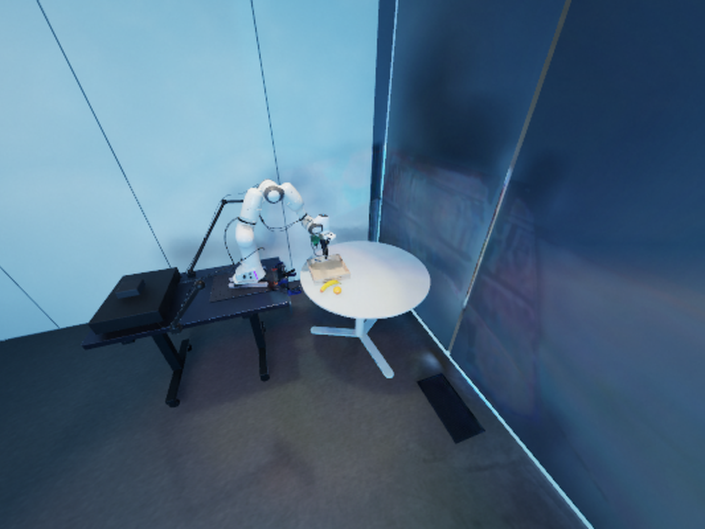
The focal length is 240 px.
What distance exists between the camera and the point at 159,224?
2.132 metres

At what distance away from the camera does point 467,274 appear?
1.818 meters

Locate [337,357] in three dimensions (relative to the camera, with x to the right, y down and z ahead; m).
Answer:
(-0.152, 0.814, 2.149)

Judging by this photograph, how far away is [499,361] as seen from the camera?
1.714 m

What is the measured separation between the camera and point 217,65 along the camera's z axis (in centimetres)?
174.2

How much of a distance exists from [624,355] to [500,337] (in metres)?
0.588

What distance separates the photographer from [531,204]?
131.5 centimetres

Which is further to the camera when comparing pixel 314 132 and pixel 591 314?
pixel 314 132

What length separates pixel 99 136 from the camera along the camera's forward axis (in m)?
1.681

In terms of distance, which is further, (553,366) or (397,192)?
(397,192)

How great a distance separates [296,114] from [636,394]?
2.664 metres

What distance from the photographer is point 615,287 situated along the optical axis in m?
1.087

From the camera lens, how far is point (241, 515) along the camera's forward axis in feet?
4.264

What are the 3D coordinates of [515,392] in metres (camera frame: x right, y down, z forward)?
(1.005, 0.802, 1.650)

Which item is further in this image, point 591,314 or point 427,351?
point 427,351

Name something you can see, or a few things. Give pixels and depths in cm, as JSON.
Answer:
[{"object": "wooden crate", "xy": [323, 275], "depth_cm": 188.6}]

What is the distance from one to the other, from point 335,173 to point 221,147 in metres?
1.070

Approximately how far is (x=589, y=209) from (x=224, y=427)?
7.834 feet
